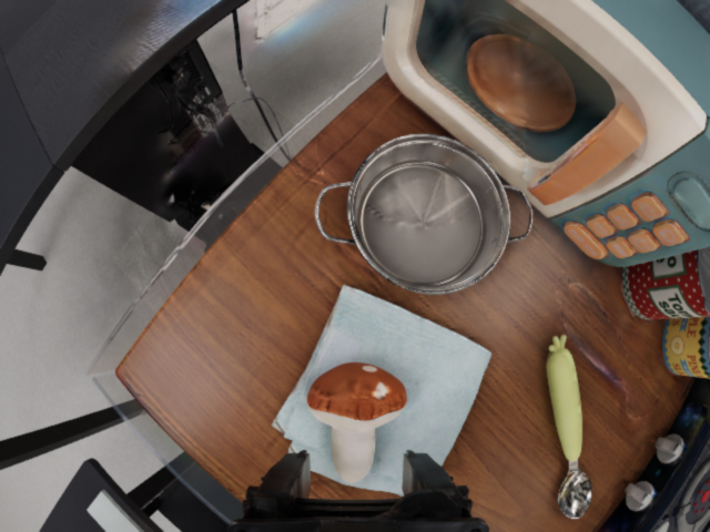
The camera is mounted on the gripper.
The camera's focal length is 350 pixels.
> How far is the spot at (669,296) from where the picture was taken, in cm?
Maybe 17.6 cm.
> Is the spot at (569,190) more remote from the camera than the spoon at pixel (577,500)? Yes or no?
No
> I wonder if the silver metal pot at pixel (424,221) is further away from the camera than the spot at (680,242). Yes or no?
Yes
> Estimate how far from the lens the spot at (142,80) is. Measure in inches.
I'd say 8.3 in.
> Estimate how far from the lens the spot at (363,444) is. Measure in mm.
Roughly 179 mm.
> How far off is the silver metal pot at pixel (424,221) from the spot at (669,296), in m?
0.189 m
